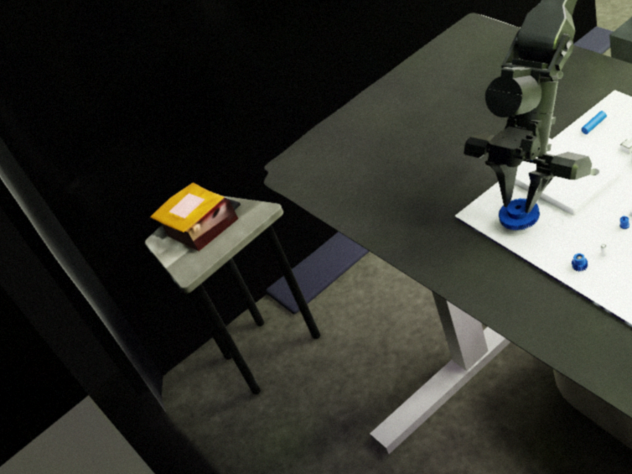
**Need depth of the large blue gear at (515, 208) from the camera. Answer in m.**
1.38 meters.

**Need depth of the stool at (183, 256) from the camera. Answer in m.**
2.16 meters.

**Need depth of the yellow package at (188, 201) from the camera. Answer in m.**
2.17 meters.

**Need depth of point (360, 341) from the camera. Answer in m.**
2.47 meters.

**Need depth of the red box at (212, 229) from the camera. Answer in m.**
2.16 meters.

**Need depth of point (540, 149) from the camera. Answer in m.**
1.28 meters.

